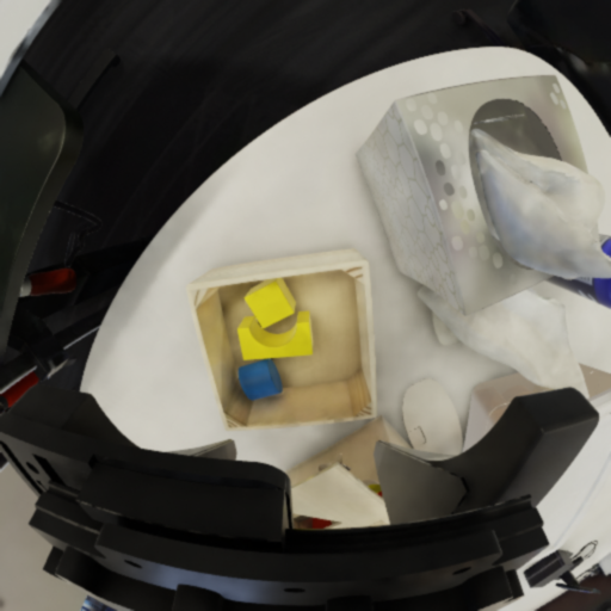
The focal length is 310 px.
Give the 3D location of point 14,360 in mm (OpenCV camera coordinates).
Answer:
(-240, 46, 175)

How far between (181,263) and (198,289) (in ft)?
0.243

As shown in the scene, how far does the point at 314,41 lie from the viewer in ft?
2.590

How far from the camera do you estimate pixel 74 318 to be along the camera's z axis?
3.625 ft

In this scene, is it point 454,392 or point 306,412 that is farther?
point 454,392

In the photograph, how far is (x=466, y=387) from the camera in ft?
1.004

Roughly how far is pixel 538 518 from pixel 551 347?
0.857 feet

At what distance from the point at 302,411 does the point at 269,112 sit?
952 millimetres

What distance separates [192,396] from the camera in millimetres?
315

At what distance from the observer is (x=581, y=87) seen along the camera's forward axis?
1.131 ft

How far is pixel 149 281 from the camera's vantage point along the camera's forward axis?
27.7 centimetres

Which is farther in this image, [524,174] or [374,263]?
[374,263]

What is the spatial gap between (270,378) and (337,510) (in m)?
0.126

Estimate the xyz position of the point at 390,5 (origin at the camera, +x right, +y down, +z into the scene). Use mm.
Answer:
(309, -1087, 724)

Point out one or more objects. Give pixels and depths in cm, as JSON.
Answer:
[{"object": "yellow block", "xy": [264, 349], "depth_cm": 25.8}, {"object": "blue block", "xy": [261, 384], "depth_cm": 27.1}, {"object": "grey tissue box", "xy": [429, 143], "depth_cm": 12.0}]

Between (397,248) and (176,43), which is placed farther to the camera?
(176,43)

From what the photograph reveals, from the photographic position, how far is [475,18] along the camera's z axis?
63.8 cm

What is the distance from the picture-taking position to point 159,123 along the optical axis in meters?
0.880
